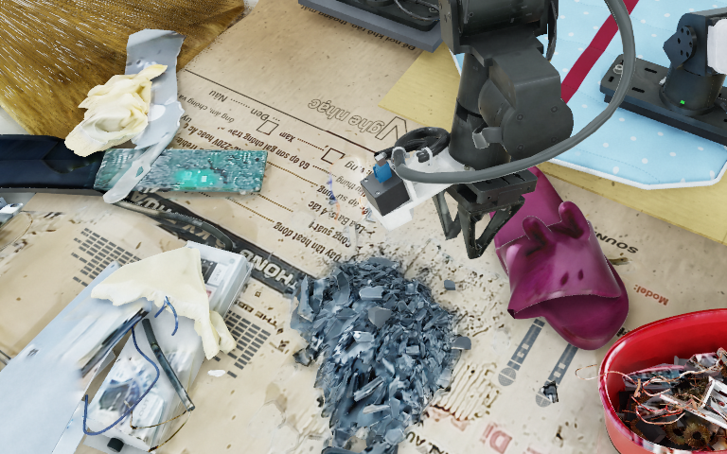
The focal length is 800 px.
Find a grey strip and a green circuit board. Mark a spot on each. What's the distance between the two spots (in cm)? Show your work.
Grey strip: at (156, 136), depth ≈ 100.5 cm
Green circuit board: at (180, 175), depth ≈ 97.5 cm
Gap across the image ≈ 6.3 cm
Depth gap = 100.5 − 97.5 = 3.0 cm
Total distance = √(gap across the image² + depth gap²) = √(6.3² + 3.0²) = 7.0 cm
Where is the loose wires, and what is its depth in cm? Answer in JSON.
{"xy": [185, 394], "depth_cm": 75.8}
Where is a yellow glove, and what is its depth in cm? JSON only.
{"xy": [141, 281], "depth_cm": 80.4}
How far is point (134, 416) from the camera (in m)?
0.757
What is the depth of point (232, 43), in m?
1.138
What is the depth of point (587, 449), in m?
0.746
